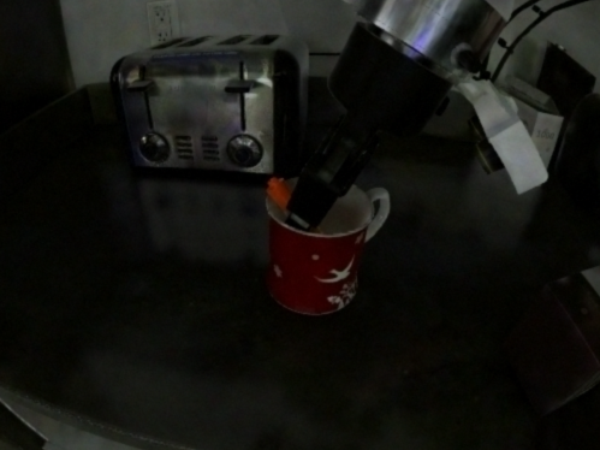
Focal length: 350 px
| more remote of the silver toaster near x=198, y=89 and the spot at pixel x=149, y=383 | The silver toaster near x=198, y=89. |
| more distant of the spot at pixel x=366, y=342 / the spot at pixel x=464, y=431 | The spot at pixel x=366, y=342. |
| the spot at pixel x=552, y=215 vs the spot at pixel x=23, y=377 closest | The spot at pixel x=23, y=377. |
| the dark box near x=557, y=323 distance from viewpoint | 22.4 centimeters. |
